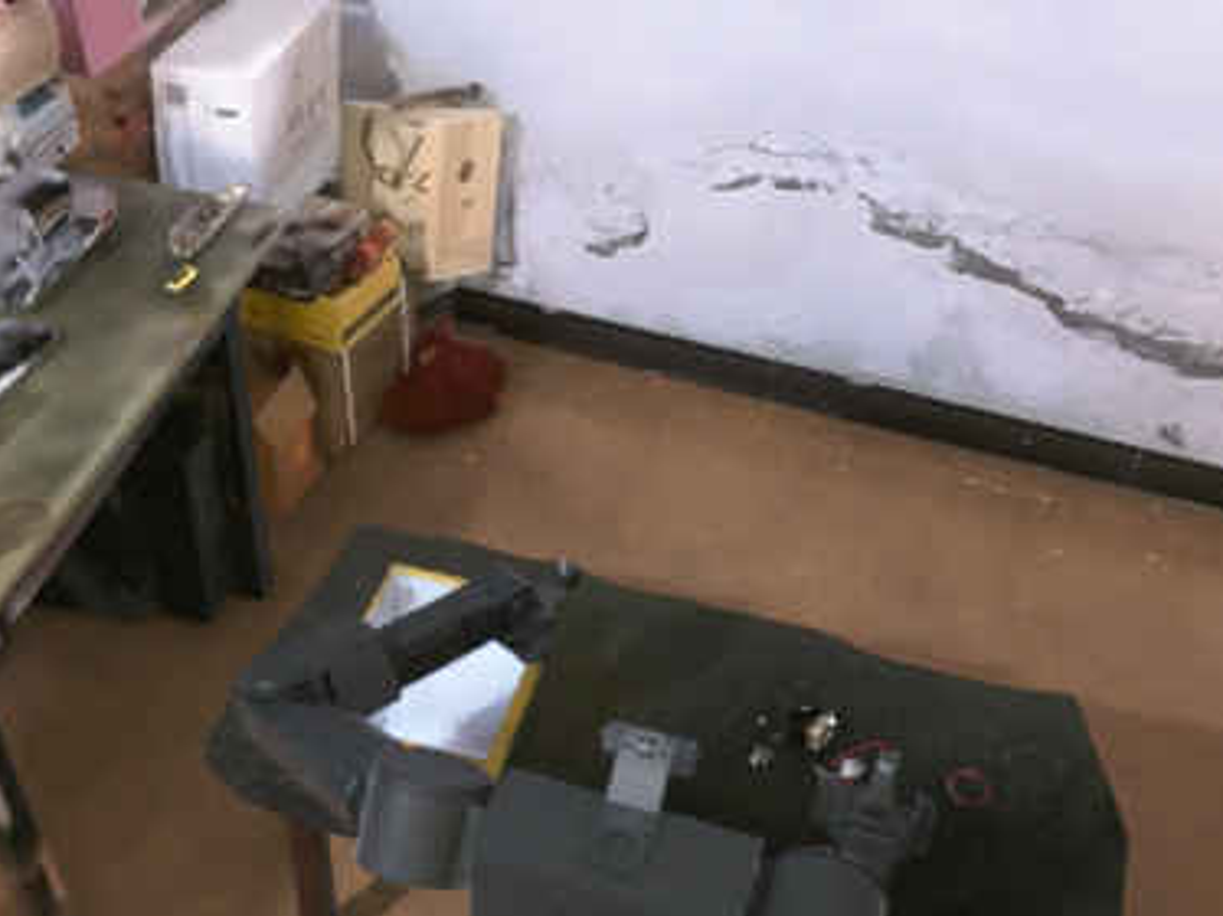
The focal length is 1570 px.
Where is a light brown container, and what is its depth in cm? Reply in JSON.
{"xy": [394, 161], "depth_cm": 322.7}
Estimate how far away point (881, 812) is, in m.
1.90
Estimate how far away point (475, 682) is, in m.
2.31
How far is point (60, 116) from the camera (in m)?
2.54
